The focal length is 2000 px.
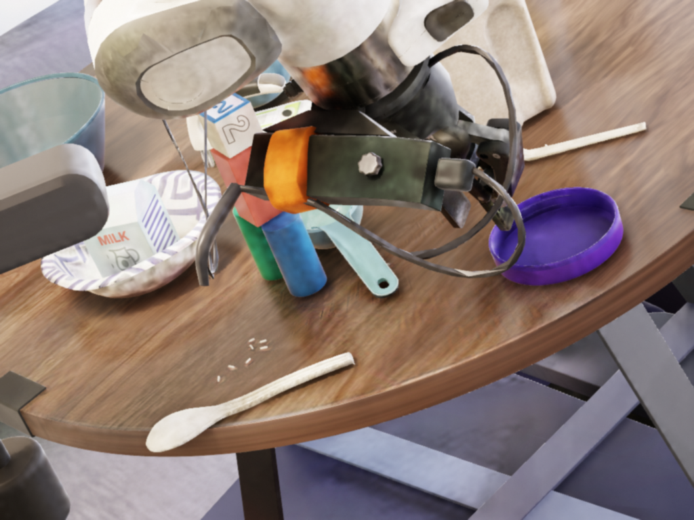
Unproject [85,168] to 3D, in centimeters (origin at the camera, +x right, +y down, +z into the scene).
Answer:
(-10.0, -3.5, 76.3)

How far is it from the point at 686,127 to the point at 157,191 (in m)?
0.406

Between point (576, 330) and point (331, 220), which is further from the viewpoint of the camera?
point (331, 220)

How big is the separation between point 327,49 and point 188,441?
0.314 meters

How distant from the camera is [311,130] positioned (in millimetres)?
1250

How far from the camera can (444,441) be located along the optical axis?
1.978 m

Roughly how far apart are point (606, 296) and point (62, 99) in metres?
0.632

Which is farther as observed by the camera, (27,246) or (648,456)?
(648,456)

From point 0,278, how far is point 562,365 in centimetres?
63.4

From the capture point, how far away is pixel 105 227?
59.68 inches

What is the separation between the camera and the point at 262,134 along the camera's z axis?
1.272 m

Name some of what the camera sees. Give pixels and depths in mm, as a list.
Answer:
- plastic fork (543, 152): 1495 mm
- cream utensil (194, 420): 1352 mm
- blue cylinder (306, 279): 1441 mm
- purple lid (570, 223): 1404 mm

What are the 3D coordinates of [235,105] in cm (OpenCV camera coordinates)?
(-7.8, -10.8, 139.4)

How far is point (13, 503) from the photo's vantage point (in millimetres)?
811

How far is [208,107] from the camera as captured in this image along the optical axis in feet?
3.962

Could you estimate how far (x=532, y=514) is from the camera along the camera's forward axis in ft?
6.025

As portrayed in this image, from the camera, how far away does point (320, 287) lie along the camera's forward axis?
144.8 centimetres

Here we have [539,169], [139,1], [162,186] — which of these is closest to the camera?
[139,1]
